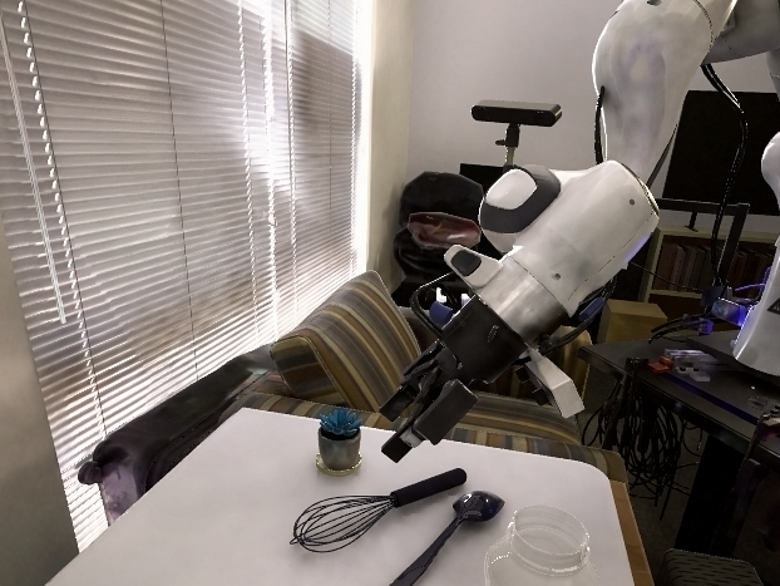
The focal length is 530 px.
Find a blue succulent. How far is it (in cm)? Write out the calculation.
Location: (341, 432)
Edge pixels: (336, 470), (341, 410)
Size in the image = √((341 − 336)² + (470 − 410)²) = 60 px
Actual size ≈ 8.4 cm
Depth = focal length × actual size / size in the image = 530 × 8.4 / 60 = 74.2 cm
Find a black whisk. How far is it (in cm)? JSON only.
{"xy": [420, 491], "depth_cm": 68.0}
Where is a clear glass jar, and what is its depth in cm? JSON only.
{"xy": [542, 584], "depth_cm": 38.5}
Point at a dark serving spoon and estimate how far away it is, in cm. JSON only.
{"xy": [473, 510], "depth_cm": 64.7}
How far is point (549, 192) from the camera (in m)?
0.498
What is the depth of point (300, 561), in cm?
58.9
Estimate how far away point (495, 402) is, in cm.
152.2
